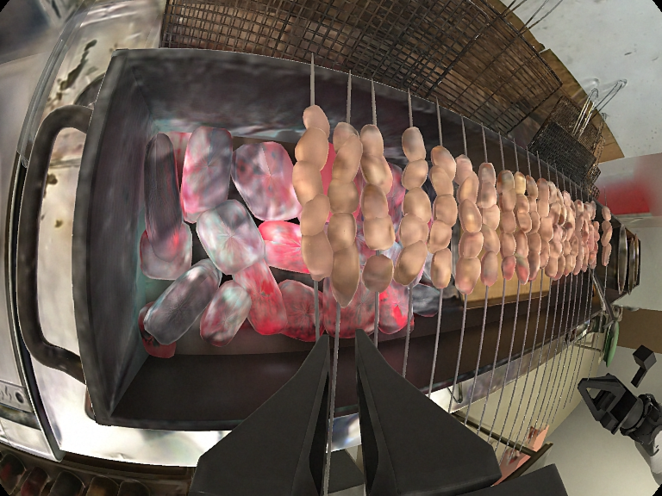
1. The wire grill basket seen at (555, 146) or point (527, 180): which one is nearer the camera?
point (527, 180)
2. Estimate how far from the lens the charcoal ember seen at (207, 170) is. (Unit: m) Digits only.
0.162
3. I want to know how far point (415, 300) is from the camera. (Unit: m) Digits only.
0.247
